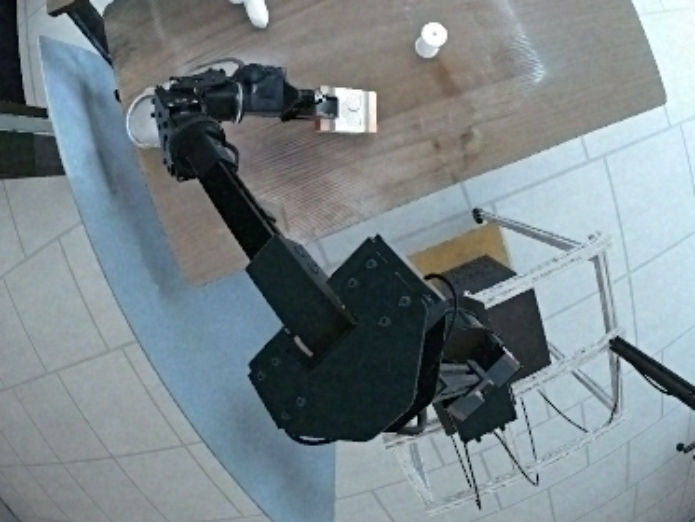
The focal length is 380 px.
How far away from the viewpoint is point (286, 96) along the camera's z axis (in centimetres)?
33.3

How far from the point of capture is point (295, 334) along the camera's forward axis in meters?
0.188

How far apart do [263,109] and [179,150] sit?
0.112 metres

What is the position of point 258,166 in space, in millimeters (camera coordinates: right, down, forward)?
(-113, -116, 454)

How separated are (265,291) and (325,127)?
0.236 m

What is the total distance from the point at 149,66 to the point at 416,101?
1.206 feet

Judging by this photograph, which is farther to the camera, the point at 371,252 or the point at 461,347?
the point at 461,347

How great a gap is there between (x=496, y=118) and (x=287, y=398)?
1.386 ft

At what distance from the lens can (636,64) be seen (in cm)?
40.3

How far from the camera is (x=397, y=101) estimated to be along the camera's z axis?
0.432 meters

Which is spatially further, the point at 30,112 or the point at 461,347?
the point at 30,112

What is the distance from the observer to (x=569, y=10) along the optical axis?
39.0cm

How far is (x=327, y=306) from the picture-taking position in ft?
0.601

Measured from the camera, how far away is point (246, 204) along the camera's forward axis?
22.1 centimetres

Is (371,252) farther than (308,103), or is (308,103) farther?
(308,103)

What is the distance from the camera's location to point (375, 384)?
0.153 m

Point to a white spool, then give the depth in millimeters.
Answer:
(435, 34), 371 millimeters

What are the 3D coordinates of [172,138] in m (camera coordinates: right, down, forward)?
(-0.129, -0.085, 0.245)
